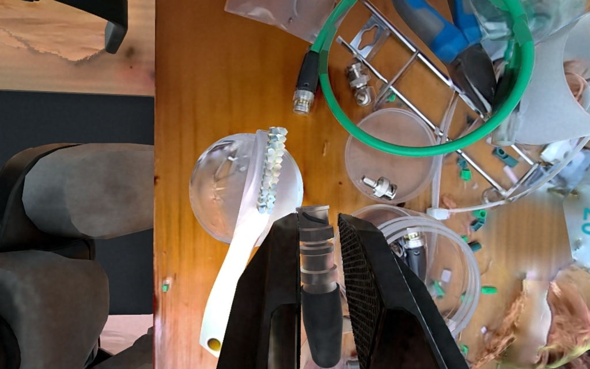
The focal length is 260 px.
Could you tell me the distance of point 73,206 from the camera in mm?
218

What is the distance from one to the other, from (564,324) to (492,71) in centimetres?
17.7

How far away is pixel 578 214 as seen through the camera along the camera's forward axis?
0.18m

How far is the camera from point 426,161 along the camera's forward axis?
0.611 ft

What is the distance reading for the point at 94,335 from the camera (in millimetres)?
243

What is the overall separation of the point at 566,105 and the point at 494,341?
6.56 inches

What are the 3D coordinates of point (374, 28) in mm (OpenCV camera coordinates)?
(55, -109, 180)

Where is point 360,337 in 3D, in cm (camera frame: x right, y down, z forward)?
(1.7, 3.9, 6.5)

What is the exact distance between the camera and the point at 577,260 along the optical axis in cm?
18.4

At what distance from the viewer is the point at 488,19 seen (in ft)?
0.53

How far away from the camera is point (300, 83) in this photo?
0.550ft

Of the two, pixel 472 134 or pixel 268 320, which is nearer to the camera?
pixel 268 320

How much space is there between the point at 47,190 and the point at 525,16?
1.181 ft

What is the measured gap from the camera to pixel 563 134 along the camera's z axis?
166mm

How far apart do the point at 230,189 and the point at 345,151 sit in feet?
0.28

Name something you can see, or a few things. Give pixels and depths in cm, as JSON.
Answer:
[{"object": "silver bnc plug", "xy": [389, 188], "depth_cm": 17.1}, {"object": "white handled brush", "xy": [253, 196], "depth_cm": 14.8}, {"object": "bnc connector", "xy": [317, 320], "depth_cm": 9.3}, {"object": "metal rack", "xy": [367, 34], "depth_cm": 18.0}, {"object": "blue handled pliers", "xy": [464, 60], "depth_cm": 16.5}, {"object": "white cable tie", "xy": [551, 159], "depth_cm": 18.7}]

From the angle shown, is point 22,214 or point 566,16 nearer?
point 566,16

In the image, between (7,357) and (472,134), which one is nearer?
(472,134)
